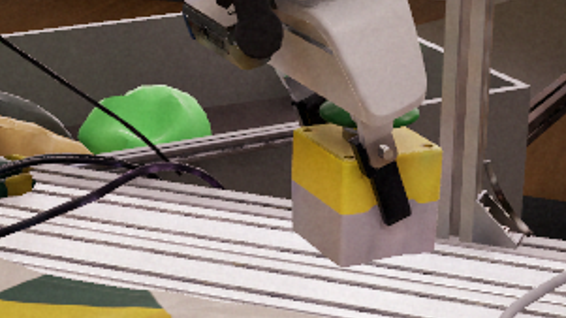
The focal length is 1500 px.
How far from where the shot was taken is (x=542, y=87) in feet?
8.737

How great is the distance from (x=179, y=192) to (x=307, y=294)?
235mm

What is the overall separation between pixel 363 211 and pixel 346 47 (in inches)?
5.48

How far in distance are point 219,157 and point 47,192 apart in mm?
316

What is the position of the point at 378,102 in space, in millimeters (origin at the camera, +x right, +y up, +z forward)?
(51, 30, 800)

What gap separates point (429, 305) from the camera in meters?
1.045

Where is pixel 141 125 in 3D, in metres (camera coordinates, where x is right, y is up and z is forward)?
(-0.151, 0.036, 1.615)

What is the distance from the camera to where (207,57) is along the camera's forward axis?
2067 mm

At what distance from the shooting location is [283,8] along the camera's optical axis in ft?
2.694

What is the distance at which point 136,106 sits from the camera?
1624 millimetres

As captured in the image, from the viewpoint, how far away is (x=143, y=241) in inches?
45.18

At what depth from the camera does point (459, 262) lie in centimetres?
111.8

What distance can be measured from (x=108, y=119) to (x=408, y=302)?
0.641m

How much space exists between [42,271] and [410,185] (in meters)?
0.321

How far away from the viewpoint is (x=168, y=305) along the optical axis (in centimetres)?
102.9

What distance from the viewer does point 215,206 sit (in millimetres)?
1217

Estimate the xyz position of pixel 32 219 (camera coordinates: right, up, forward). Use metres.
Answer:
(-0.192, -0.046, 1.152)
